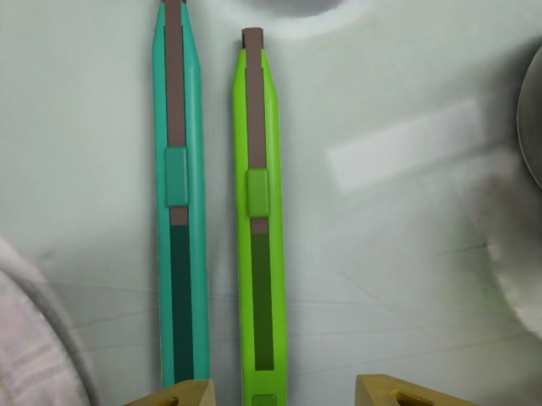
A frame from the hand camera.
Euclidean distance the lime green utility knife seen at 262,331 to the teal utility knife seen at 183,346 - 2cm
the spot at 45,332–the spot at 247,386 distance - 6cm
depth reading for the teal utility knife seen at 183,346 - 14cm
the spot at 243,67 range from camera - 14cm
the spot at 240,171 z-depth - 14cm
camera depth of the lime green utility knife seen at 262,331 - 14cm
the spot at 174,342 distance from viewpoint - 14cm
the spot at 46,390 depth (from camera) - 14cm
